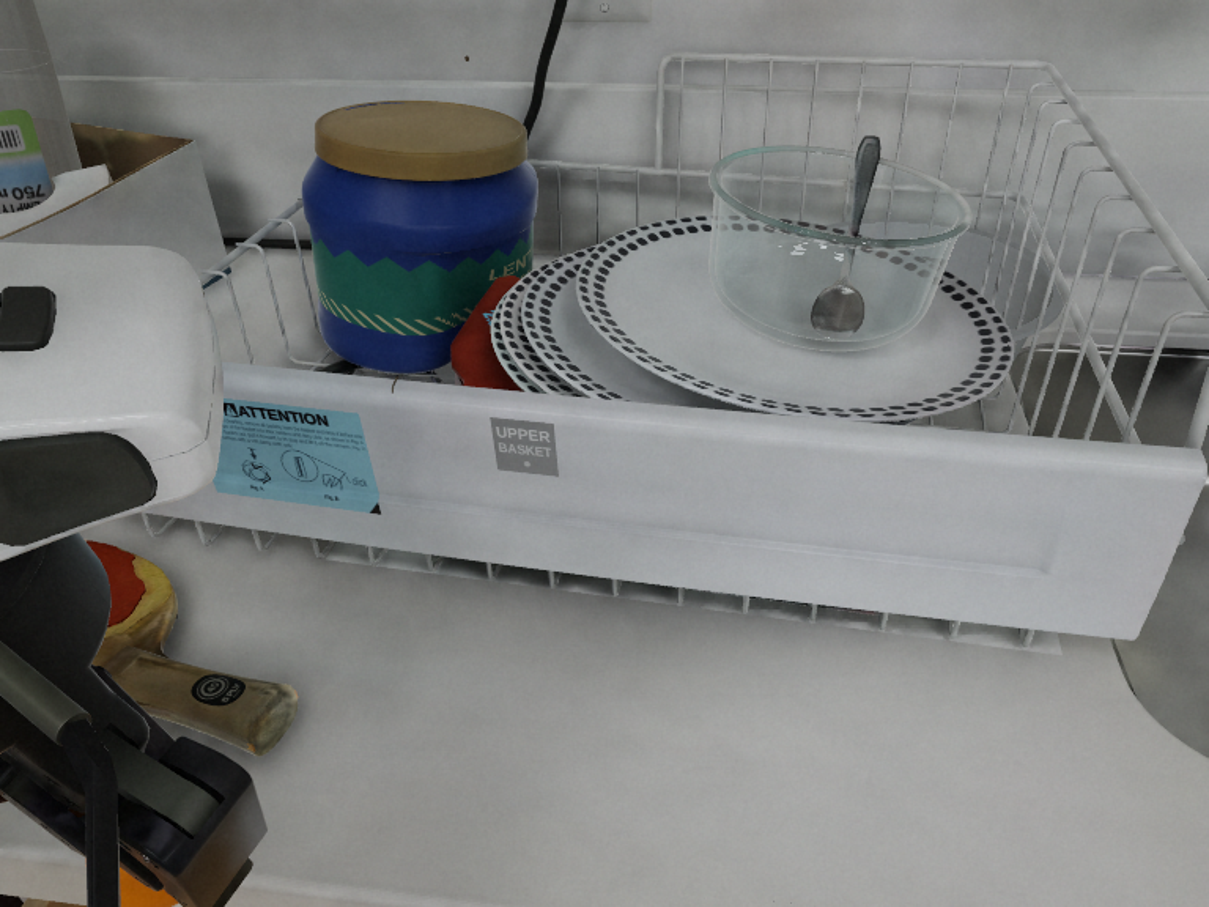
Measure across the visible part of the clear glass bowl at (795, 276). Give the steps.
Physical size: about 13.3 cm
Opposite edges: (711, 233), (946, 266)
Size in pixels = sqrt((946 - 711)^2 + (266 - 233)^2) = 237 px
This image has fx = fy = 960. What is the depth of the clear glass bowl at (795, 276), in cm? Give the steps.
Depth = focal length * physical size / size in pixels = 960 * 13.3 / 237 = 53.9 cm
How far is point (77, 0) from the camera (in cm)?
82.9
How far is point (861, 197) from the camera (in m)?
0.60
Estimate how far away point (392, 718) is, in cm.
46.0
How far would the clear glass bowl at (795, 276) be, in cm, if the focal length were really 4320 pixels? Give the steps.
Depth = focal length * physical size / size in pixels = 4320 * 13.3 / 237 = 242.4 cm
